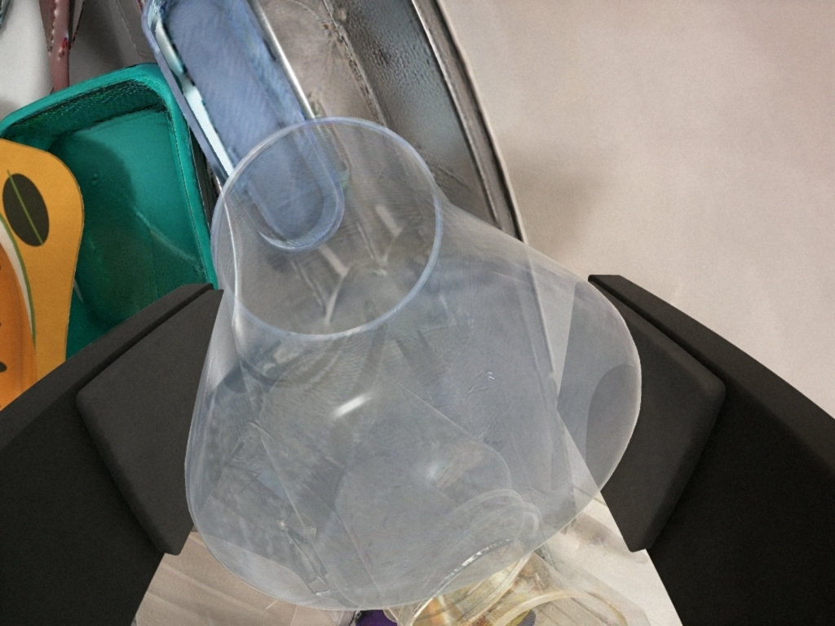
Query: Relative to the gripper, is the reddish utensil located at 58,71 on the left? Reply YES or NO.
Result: YES
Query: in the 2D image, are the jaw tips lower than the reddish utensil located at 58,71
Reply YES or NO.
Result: YES
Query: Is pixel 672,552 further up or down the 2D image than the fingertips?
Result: down
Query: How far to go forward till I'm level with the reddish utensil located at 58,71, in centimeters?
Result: 9.8 cm
